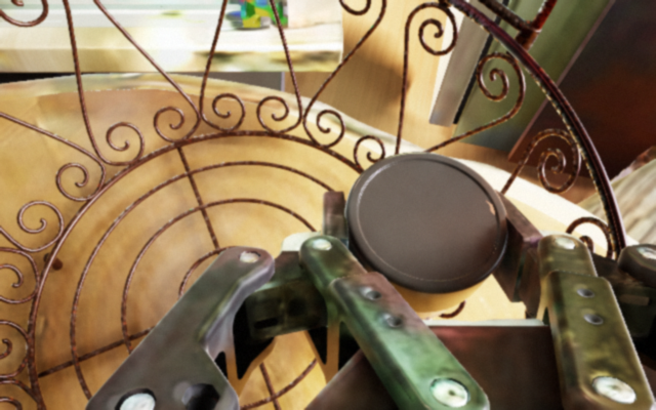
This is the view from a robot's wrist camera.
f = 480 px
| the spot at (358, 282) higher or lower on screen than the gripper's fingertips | Lower. |
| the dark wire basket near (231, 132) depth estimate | 30.1 centimetres. |
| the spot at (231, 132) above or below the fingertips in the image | Above. |
